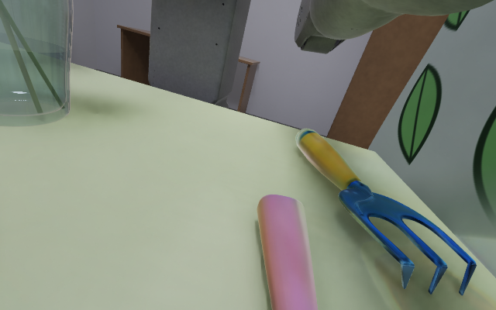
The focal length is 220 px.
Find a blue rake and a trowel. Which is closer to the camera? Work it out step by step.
Blue rake: at (319, 151), depth ≈ 27.2 cm
Trowel: at (297, 274), depth ≈ 11.4 cm
Comparison: 11.4 < 27.2
Answer: trowel
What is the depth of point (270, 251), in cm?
12.5
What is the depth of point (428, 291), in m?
0.152
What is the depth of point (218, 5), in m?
0.453
